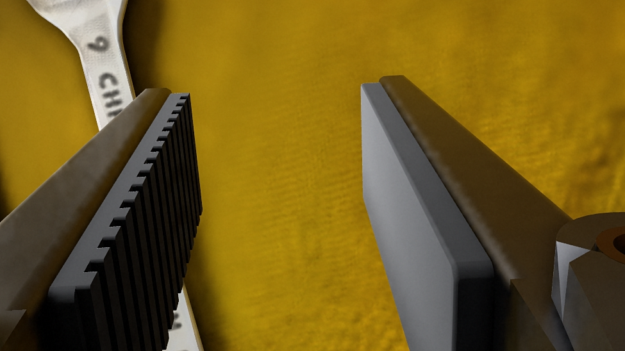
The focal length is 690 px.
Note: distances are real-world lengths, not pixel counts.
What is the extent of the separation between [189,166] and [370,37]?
2.80 inches

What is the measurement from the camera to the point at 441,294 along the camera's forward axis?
0.056m

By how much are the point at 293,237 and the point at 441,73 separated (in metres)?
0.051

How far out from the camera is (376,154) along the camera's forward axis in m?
0.094

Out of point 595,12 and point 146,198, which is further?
point 595,12

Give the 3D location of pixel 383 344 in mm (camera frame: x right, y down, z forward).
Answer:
(17, 40, 161)

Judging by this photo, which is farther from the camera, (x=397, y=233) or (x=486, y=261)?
(x=397, y=233)

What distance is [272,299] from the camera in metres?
0.159

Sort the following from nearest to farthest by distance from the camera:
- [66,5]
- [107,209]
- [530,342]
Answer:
[530,342], [107,209], [66,5]

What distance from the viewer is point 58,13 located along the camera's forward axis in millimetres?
150

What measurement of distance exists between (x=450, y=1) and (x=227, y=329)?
0.303 feet

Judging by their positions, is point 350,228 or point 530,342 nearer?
point 530,342

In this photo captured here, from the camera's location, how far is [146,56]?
156 millimetres

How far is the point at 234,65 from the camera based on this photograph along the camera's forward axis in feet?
0.515

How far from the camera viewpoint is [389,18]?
0.159 metres

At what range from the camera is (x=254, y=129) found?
0.158 meters

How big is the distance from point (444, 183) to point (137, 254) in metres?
0.031

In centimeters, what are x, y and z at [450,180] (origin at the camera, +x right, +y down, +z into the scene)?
(1.3, 0.0, 6.6)

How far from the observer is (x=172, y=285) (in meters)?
0.084

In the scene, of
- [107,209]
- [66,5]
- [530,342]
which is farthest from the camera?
[66,5]

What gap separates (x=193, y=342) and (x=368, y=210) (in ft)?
0.217

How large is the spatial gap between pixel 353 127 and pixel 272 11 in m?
0.033

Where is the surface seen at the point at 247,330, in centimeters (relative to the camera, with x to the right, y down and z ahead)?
(-1.5, 3.6, 15.9)
